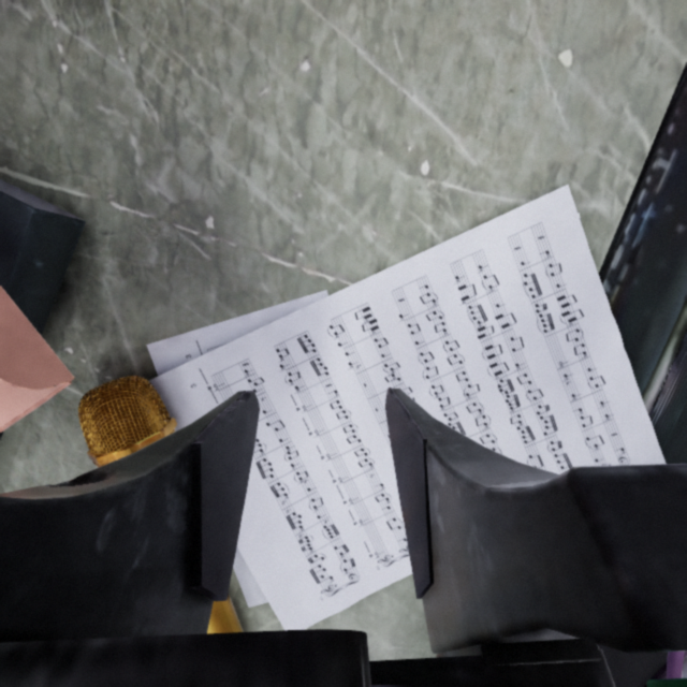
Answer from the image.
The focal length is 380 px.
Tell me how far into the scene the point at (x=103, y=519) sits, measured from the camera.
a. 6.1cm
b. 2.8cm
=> a.
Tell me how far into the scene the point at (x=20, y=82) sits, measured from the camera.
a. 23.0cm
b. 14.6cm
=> a.
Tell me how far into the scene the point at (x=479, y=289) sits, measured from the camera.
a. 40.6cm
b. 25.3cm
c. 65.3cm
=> b.
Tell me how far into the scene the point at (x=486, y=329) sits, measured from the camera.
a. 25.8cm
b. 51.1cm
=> a.
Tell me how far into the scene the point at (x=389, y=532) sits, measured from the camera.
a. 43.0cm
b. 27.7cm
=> b.
